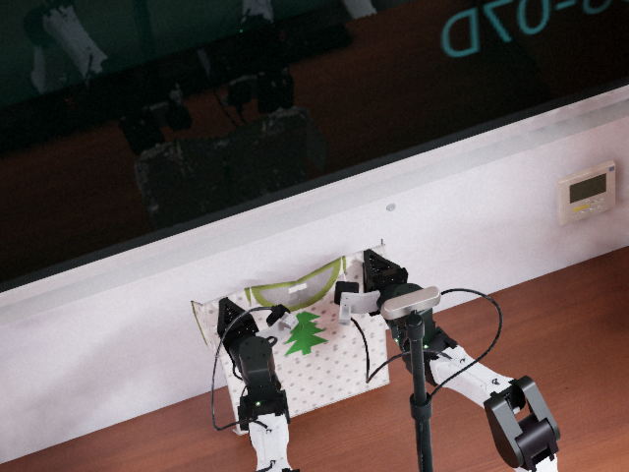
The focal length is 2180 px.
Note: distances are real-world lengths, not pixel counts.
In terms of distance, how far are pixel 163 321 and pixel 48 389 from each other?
9.94 inches

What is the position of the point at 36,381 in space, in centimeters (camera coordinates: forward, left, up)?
(406.2, 51.7, -27.0)

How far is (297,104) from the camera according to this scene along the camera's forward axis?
3.908m

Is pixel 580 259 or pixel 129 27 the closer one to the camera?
pixel 129 27

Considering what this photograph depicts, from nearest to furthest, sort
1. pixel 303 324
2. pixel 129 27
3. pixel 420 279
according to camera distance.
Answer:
pixel 129 27
pixel 303 324
pixel 420 279

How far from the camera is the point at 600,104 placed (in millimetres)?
4174

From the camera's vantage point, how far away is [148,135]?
12.565ft

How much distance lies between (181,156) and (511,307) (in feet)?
2.677

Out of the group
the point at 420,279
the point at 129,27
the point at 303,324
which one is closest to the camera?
the point at 129,27

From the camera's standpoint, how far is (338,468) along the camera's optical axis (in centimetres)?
408.8

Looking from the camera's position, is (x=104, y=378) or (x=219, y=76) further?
(x=104, y=378)

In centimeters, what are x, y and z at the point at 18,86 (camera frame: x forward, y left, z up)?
(365.4, 49.6, 25.1)

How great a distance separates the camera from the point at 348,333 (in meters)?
4.033

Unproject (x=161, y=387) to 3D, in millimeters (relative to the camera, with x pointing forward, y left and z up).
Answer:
(4198, 294, -292)

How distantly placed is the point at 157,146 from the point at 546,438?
863 millimetres

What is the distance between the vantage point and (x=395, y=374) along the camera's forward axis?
4.236 meters

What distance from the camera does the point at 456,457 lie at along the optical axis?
4.078 metres

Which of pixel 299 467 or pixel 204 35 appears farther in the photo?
pixel 299 467

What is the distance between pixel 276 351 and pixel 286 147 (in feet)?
1.229

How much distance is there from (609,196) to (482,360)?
1.340 ft

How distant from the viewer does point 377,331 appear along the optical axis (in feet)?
13.321

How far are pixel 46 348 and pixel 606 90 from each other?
3.833 feet

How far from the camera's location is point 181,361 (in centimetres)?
416.8
